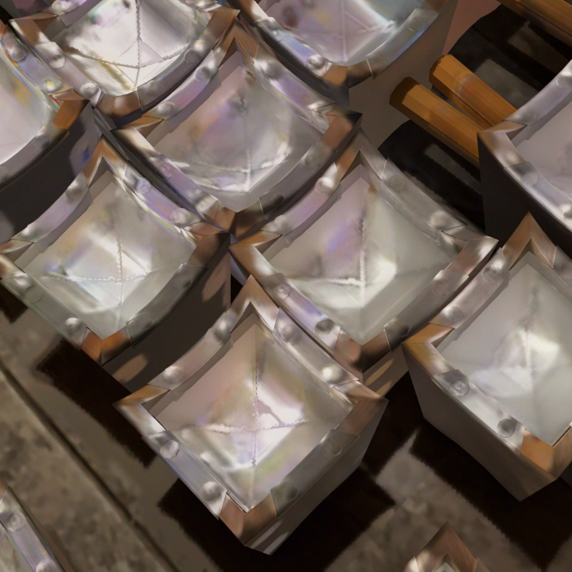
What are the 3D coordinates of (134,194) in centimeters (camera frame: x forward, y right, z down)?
(56.3, -7.7, -4.6)

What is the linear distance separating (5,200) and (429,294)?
22.9cm

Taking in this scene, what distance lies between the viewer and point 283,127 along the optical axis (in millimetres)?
591

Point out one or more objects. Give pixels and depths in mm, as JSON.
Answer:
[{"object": "square container", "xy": [253, 428], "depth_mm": 541}]

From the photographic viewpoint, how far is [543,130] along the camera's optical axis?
56.8 cm

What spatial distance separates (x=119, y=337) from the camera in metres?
0.527

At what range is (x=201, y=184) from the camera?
577 mm

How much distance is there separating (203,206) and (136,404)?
4.31 inches

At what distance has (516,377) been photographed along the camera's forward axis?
21.19 inches

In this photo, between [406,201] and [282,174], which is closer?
[406,201]

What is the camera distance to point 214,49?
0.587 meters

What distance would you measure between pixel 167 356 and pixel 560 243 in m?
0.213

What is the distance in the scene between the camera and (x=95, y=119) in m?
0.618

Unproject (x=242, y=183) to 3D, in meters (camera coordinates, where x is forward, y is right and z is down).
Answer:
(0.593, -0.023, -0.055)

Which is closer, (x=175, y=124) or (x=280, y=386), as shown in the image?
(x=280, y=386)

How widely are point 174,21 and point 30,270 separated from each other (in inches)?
6.50

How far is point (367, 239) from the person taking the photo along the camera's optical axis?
0.568m

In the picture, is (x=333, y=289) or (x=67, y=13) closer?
(x=333, y=289)
